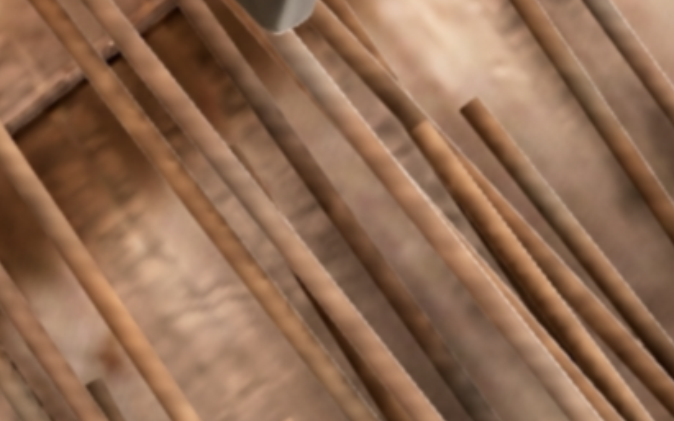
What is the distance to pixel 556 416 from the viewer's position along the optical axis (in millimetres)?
393

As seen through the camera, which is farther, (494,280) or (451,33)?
(451,33)

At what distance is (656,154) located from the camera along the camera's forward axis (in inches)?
15.79

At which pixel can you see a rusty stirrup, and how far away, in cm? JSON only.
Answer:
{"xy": [533, 348], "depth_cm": 35.4}

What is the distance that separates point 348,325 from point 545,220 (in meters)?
0.04

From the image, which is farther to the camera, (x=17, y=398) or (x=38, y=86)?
(x=38, y=86)

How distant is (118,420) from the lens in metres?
0.37

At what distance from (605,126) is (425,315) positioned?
0.140 feet

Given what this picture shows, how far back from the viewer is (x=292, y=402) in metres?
0.39

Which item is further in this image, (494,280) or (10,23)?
(10,23)

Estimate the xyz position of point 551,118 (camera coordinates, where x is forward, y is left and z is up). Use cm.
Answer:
(40.2, -3.5, 1.5)

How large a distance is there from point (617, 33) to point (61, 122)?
9.1 centimetres

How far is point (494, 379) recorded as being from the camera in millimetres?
394

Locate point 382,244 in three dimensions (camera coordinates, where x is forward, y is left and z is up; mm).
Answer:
(397, -7, -6)

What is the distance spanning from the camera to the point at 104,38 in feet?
1.32

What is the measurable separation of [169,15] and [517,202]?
0.07m

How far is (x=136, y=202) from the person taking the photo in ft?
1.30

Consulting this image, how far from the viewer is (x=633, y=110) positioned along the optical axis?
1.320 feet
